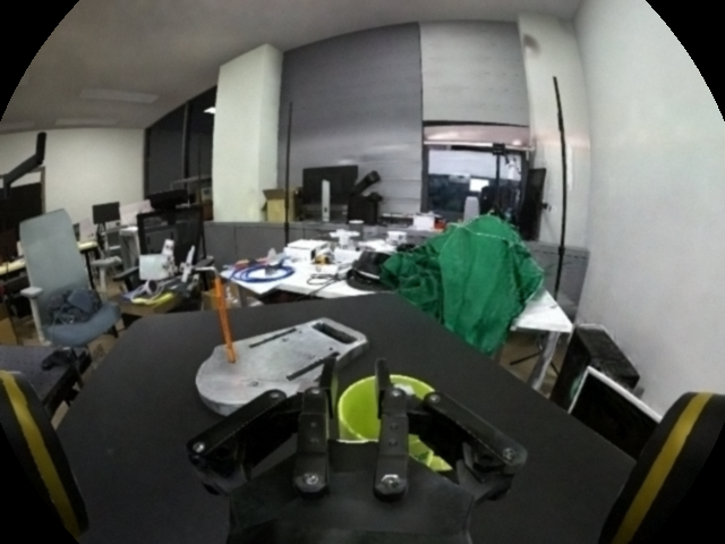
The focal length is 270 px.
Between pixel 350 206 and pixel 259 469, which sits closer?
pixel 259 469

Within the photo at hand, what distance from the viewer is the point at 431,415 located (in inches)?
4.43

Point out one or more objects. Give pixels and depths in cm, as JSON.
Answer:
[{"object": "crumpled dark cloth", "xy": [77, 299], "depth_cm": 86.6}, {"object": "orange hex key", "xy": [216, 273], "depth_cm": 32.3}, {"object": "green cloth", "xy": [468, 260], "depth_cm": 68.7}]

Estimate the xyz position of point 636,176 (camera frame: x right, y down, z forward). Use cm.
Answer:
(138.4, -48.4, 79.9)

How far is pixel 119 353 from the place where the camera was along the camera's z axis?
0.35 m

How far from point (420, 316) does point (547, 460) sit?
40.8 centimetres

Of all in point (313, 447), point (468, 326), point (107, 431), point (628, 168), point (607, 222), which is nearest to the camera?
point (313, 447)

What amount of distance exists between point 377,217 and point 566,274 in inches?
57.38

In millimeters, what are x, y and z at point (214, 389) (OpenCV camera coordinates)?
(-194, 154, 295)

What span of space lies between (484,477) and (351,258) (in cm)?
112.2

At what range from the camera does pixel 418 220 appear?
6.061 feet

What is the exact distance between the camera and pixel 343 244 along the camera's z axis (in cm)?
122.1

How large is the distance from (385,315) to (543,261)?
153.6 centimetres

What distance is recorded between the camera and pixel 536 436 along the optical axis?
23.4 centimetres

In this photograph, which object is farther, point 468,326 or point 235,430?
point 468,326

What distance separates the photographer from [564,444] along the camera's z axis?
210 mm

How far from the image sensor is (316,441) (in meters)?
0.09

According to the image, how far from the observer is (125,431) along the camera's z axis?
0.20 m
